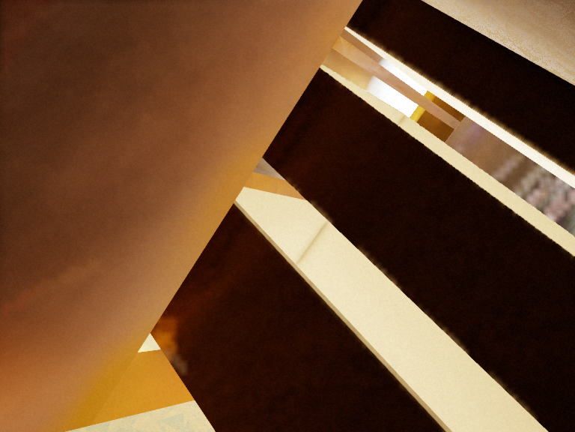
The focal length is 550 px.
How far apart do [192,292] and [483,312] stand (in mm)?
332

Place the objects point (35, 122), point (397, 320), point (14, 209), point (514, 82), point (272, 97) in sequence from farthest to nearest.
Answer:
1. point (397, 320)
2. point (272, 97)
3. point (514, 82)
4. point (14, 209)
5. point (35, 122)

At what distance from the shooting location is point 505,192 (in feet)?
2.384

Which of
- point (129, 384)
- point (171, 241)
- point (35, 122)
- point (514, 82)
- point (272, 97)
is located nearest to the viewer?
point (35, 122)

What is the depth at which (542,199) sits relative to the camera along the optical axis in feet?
4.540

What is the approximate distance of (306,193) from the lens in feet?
1.817

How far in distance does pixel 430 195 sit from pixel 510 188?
2.513ft

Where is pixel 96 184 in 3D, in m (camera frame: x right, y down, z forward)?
(-0.157, -0.026, 0.451)

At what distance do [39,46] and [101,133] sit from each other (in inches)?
3.38

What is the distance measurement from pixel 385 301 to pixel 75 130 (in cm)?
54.4

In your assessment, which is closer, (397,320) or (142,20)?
(142,20)

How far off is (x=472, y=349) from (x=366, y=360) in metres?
0.099

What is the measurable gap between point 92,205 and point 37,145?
0.268ft

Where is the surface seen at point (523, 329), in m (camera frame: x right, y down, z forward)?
(0.182, 0.087, 0.421)

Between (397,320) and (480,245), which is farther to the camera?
(397,320)

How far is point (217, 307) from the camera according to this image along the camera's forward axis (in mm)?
612

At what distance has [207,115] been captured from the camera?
1.574 ft

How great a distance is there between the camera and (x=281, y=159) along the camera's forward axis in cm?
57.7

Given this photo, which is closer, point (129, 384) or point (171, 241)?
point (171, 241)

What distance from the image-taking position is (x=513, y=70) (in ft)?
1.462

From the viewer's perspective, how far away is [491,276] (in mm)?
439

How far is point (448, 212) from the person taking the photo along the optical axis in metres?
0.466

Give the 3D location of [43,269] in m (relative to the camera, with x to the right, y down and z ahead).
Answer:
(-0.211, 0.046, 0.473)
